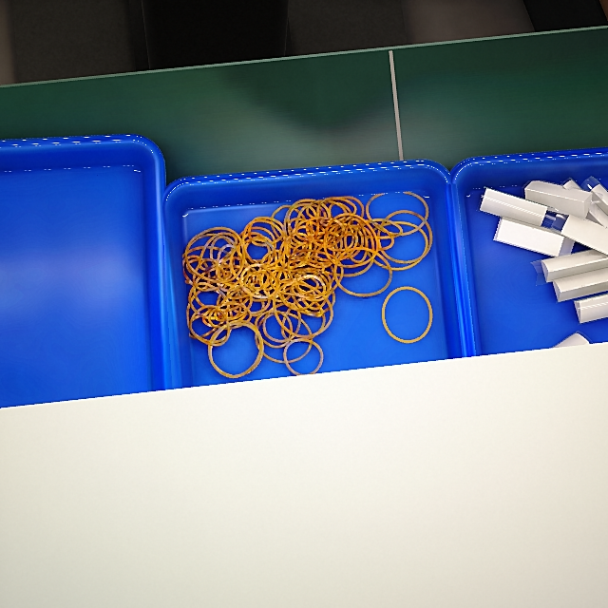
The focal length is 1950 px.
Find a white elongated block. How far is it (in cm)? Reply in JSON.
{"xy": [567, 227], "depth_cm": 162.9}
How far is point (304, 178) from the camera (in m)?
1.62
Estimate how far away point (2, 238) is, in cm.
163.0
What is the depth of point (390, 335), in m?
1.62
